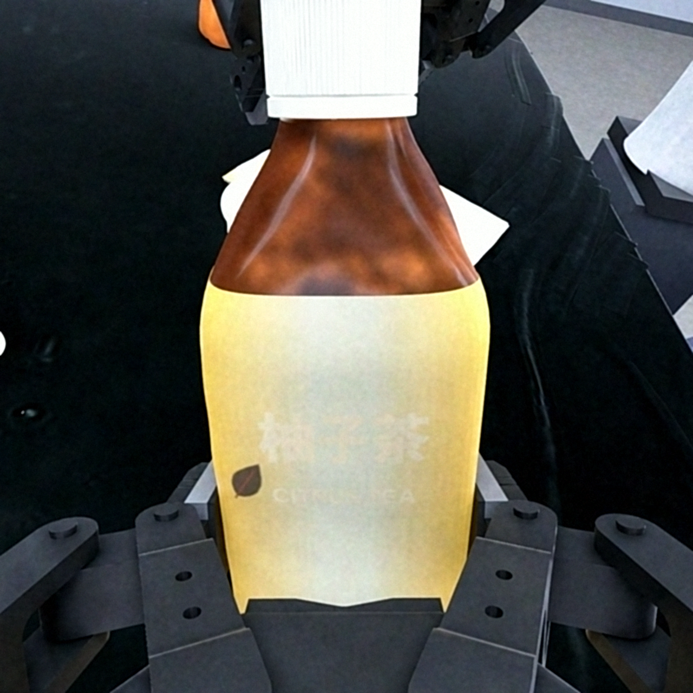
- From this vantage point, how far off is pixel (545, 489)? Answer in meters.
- Judging by eye, pixel (545, 489) is 0.323 m from the camera.
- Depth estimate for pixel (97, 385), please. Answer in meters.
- Pixel (97, 385) lies at roughly 0.312 m from the camera.
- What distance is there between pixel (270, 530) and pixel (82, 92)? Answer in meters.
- The Euclidean distance from pixel (270, 530) to pixel (82, 92) measures 0.533 m.
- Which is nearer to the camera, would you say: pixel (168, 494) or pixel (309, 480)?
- Between pixel (168, 494) and pixel (309, 480), the one more in the foreground is pixel (309, 480).
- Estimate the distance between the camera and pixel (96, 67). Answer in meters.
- Measured from the camera, pixel (96, 67) is 0.540 m away.
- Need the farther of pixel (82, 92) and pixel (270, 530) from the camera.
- For pixel (82, 92) versus pixel (270, 530), the deeper object is pixel (82, 92).
